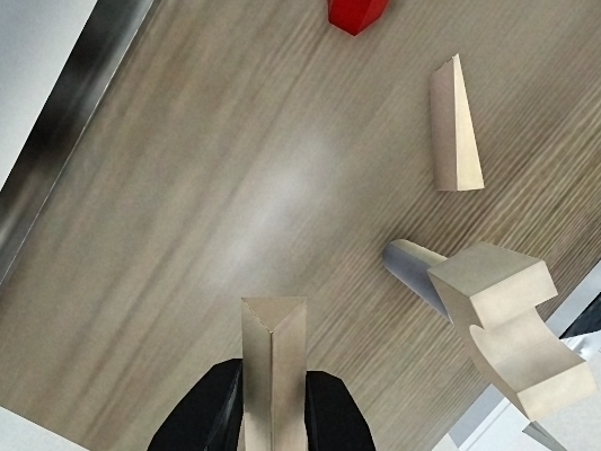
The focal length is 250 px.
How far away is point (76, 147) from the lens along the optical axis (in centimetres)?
18.3

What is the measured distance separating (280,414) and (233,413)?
0.015 m

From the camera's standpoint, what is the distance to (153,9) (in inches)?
6.88

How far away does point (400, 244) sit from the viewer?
0.196m

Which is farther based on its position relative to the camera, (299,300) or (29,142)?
(29,142)

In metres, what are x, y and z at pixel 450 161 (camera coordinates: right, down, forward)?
(0.108, -0.045, 0.181)

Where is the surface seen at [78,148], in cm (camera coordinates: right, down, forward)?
(-17.3, -5.9, 18.6)

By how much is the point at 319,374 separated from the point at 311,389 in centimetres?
1.0

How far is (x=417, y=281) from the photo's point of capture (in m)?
0.153

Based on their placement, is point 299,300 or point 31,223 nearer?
point 299,300

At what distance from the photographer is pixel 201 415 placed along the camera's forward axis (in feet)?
0.214

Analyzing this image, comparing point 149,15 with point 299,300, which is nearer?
point 299,300

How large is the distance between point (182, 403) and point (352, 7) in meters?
0.224

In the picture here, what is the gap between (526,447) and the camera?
30.5 centimetres

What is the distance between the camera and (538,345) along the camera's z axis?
10.6cm

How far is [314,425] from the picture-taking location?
2.72 inches

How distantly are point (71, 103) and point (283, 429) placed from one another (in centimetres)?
24.8
